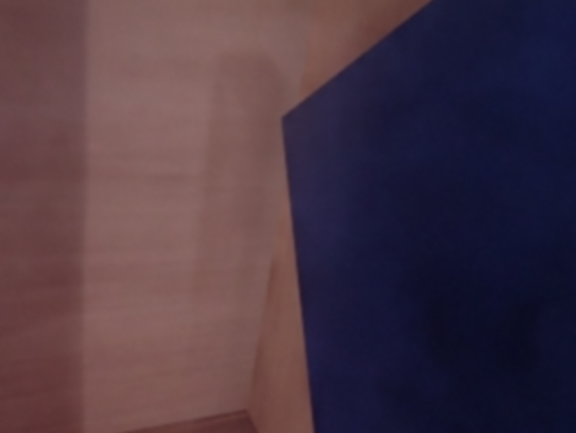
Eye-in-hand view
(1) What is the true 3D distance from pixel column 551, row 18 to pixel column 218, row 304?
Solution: About 37.5 centimetres.
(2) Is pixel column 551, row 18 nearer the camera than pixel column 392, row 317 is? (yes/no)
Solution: Yes.
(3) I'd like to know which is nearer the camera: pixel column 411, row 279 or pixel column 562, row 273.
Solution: Pixel column 562, row 273.
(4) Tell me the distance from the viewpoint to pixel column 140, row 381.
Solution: About 53.8 centimetres.
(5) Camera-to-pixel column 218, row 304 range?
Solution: About 53.0 centimetres.
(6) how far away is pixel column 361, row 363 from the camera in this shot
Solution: About 32.1 centimetres.
